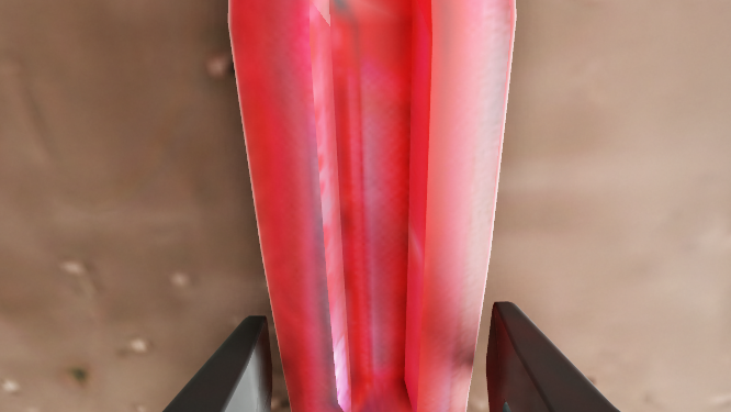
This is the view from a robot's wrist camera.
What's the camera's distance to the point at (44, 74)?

It's 10.3 cm away.

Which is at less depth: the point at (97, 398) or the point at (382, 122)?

Closer: the point at (382, 122)

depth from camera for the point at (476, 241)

It's about 8.7 cm away.

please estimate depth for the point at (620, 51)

I'd estimate 10.0 cm.

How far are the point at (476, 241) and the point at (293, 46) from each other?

It comes to 3.1 cm.

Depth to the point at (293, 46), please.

The camera is 7.2 cm from the point at (293, 46).

